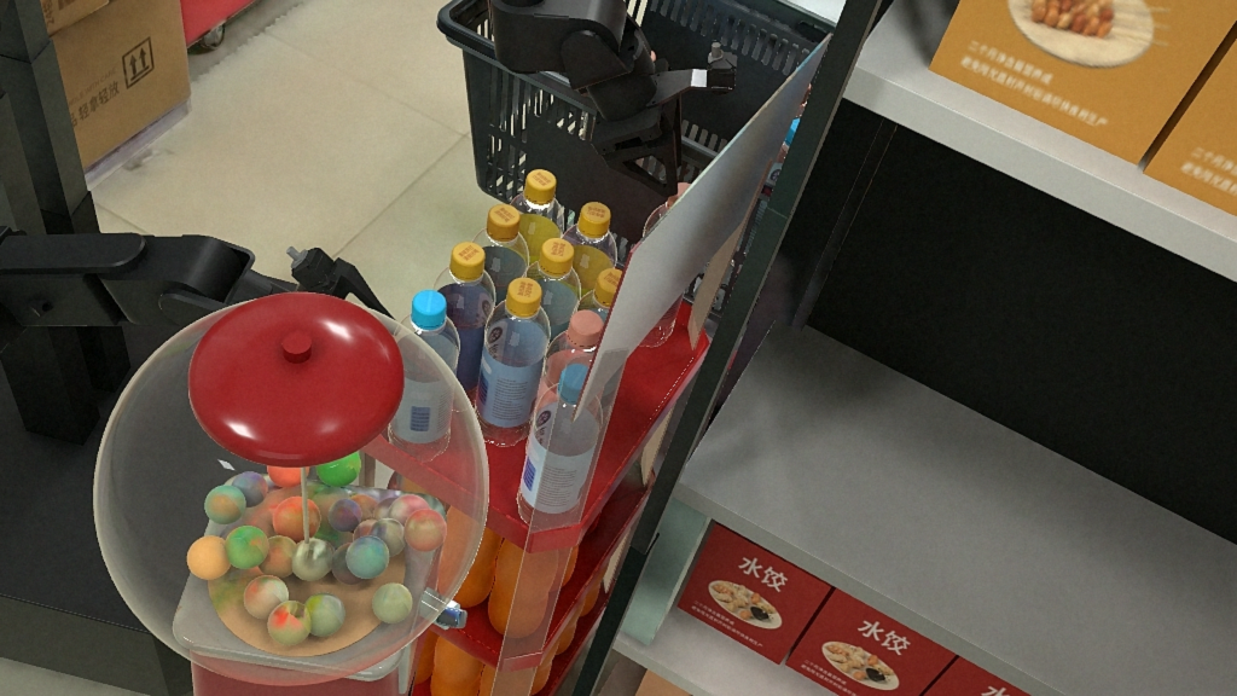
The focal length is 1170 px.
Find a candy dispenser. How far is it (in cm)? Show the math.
Pixel: (332, 558)
Edges: (93, 494), (489, 494)
Apparent size = 489 - 93 = 396 px
Real size ≈ 23.1 cm
Depth = focal length * real size / apparent size = 1170 * 23.1 / 396 = 68.2 cm
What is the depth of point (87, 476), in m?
1.58
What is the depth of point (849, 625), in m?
1.21
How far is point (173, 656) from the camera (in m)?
1.53
